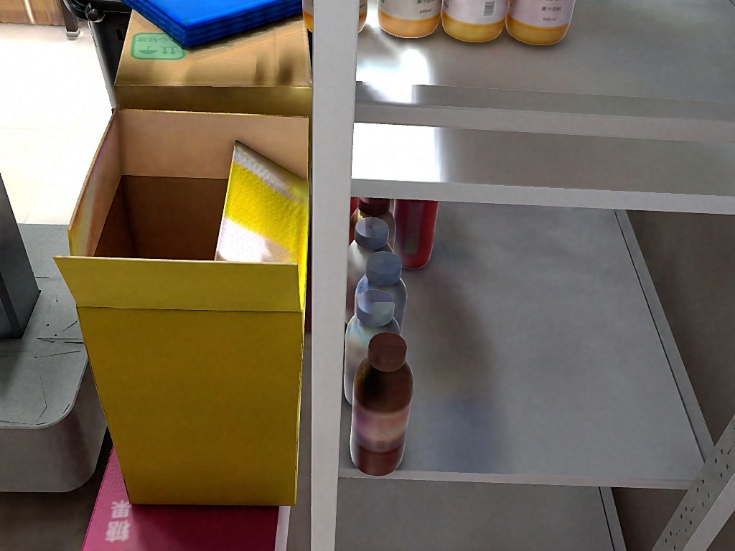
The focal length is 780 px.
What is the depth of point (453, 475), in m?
0.934
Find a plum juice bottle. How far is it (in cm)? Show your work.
Location: (382, 422)
Opposite edges: (352, 399), (410, 408)
Size in the image = sqrt((410 - 352)^2 + (408 - 399)^2) = 59 px
Physical size: about 6.4 cm
Depth = focal length * physical size / size in the image = 780 * 6.4 / 59 = 84.6 cm
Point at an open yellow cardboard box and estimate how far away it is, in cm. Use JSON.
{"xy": [202, 431], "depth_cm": 84.6}
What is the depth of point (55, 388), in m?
1.289
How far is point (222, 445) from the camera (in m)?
0.866
